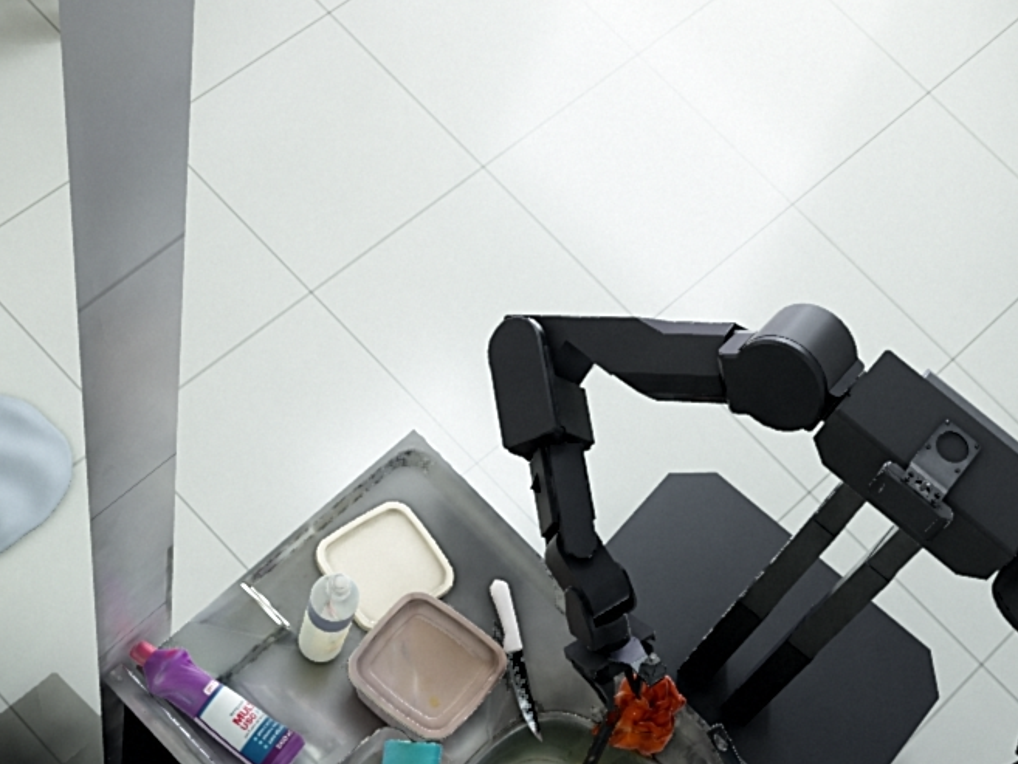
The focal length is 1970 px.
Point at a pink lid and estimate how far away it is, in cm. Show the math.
Pixel: (416, 685)
Opposite edges: (375, 624), (476, 705)
Apparent span = √((476 − 375)² + (705 − 624)²) = 129 px
True span ≈ 16.5 cm
Distance = focal length × true span / apparent span = 1970 × 16.5 / 129 = 252.0 cm
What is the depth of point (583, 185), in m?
3.950
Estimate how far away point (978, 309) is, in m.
4.039
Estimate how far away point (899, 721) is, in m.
3.339
